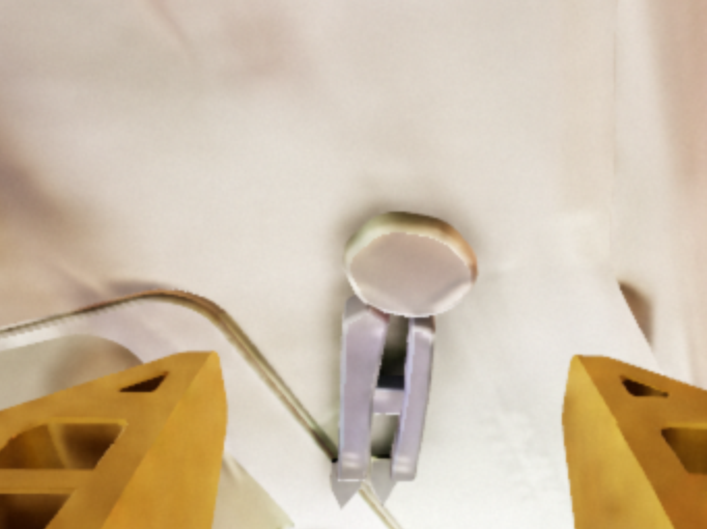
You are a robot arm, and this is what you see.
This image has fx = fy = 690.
The point at (34, 430) appears at a camera distance of 8 cm.
The point at (703, 233) appears at a camera distance of 14 cm.
Depth-wise, of the point at (703, 239) and the point at (164, 527), the nearer is the point at (164, 527).
The distance from the camera to the point at (591, 484) is 9 cm.
The point at (34, 430) and the point at (591, 484) are 6 cm apart.
Straight-line distance, the point at (164, 527) to the point at (703, 239): 12 cm.
